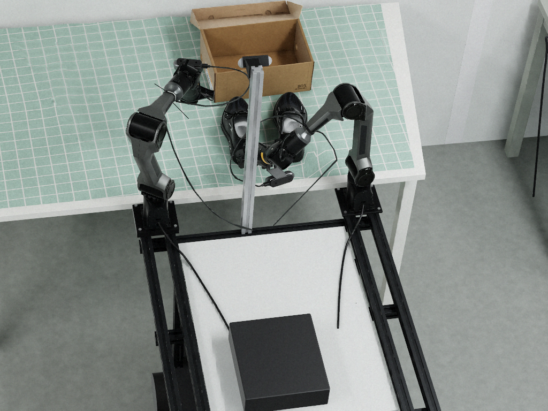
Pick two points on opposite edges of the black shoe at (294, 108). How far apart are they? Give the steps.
True size: about 10.3 cm
Opposite edges: (276, 102), (307, 112)
Apparent size = sqrt((307 - 276)^2 + (112 - 102)^2) = 33 px
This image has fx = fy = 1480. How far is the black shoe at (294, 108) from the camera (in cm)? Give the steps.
Distance from the camera = focal length * true size / apparent size = 1480 * 10.3 / 33 = 461.9 cm
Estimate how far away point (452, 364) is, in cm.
498.1
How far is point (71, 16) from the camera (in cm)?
489.2
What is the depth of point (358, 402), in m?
4.008
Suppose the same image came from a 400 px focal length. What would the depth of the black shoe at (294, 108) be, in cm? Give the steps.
Distance from the camera = focal length * true size / apparent size = 400 * 10.3 / 33 = 124.8 cm
